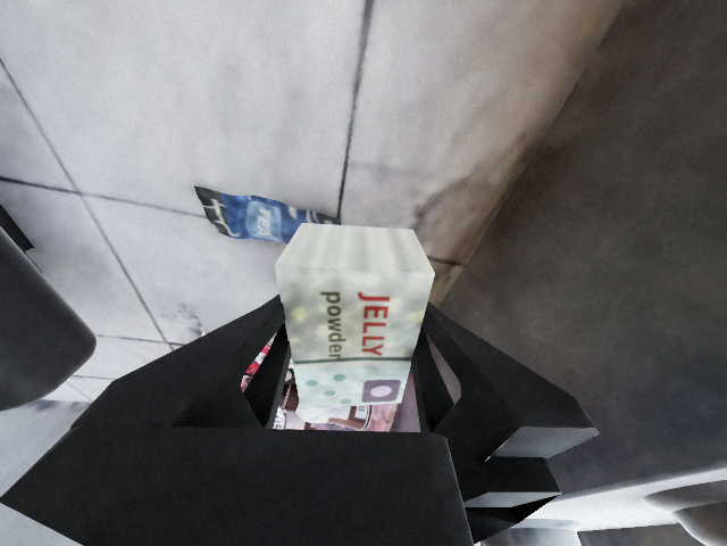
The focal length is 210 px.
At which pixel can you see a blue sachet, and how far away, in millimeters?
(231, 217), 177 millimeters

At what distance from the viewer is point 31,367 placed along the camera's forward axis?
0.151 m

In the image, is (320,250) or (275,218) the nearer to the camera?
(320,250)

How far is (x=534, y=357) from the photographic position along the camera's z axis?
0.413ft

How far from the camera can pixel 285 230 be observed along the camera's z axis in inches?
7.02

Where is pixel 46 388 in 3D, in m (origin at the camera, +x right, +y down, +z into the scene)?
(-0.243, 0.088, 0.162)

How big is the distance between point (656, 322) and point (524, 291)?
60 millimetres

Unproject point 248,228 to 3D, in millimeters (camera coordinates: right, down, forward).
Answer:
(-97, -38, 178)

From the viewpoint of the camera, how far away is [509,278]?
15.5 centimetres

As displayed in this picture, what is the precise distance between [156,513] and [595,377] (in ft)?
0.497

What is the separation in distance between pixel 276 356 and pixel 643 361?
14.9 cm

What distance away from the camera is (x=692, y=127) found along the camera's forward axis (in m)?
0.080

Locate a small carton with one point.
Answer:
(379,314)

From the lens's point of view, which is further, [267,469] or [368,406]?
[368,406]

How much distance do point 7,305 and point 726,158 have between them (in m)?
0.358

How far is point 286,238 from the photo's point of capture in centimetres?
18.3

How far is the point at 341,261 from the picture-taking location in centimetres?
8.2

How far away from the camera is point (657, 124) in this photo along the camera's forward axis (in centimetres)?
9.0
